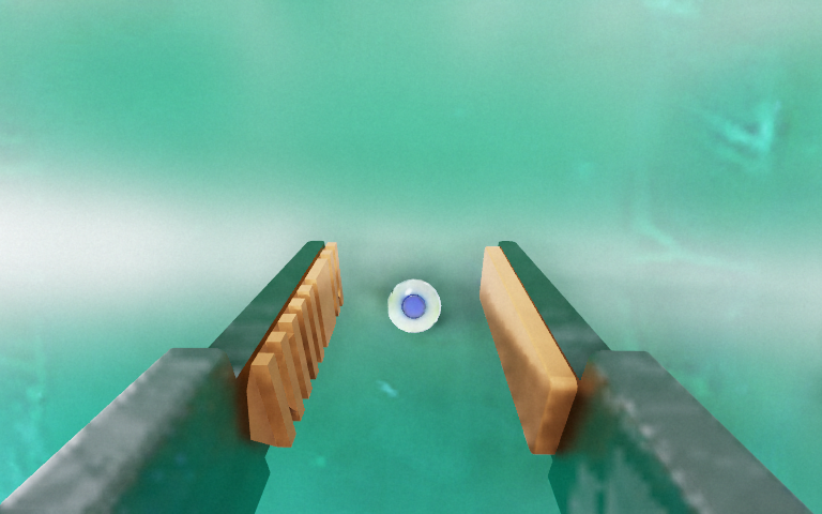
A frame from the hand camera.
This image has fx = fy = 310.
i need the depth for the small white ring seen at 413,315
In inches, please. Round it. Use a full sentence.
From the viewpoint of this photo, the small white ring seen at 413,315 is 3 in away.
